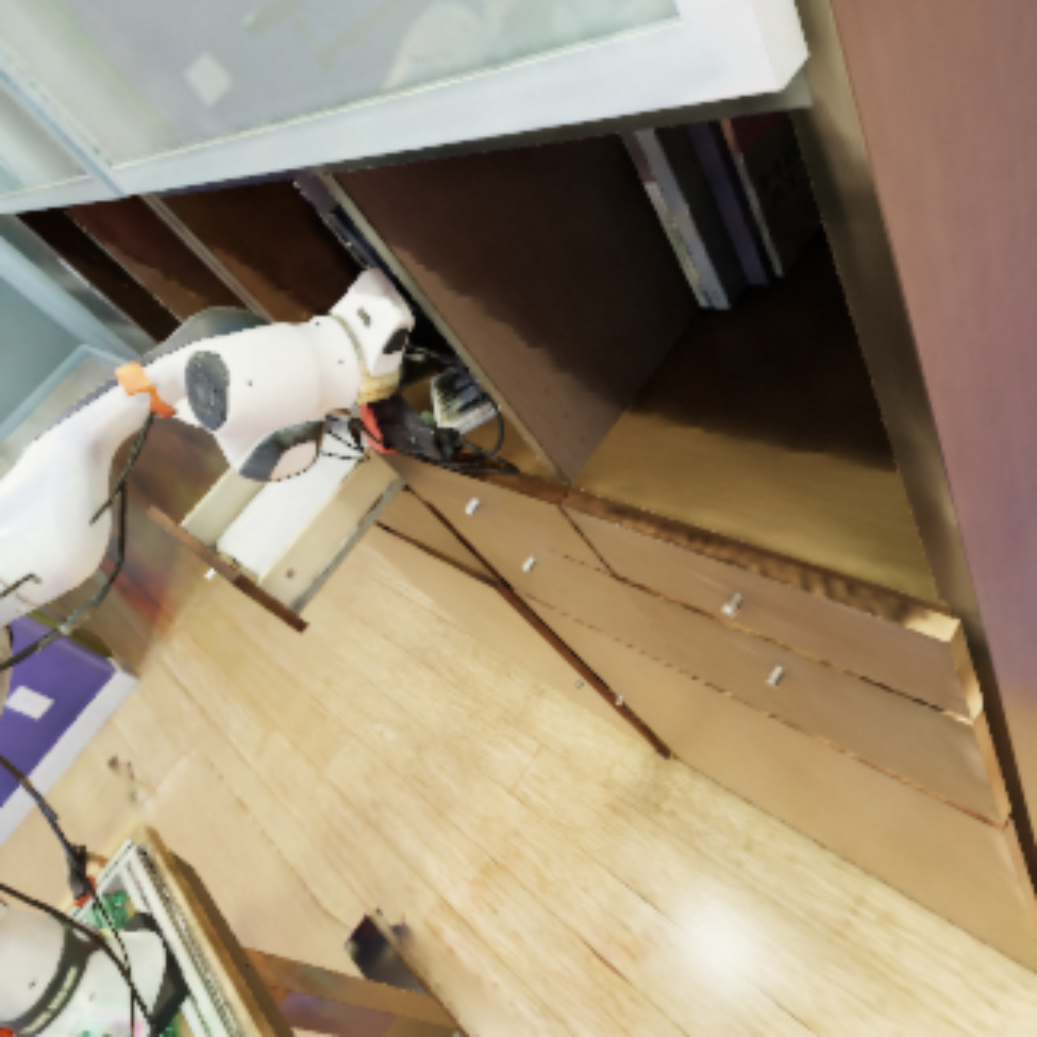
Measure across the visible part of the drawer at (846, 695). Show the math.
Real span ~ 36.1 cm
Endpoints: (619, 586), (998, 769)
Apparent span = sqrt((998 - 619)**2 + (769 - 586)**2) = 421 px
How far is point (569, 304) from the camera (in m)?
0.66
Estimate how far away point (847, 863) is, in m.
1.41
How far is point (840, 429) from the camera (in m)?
0.59
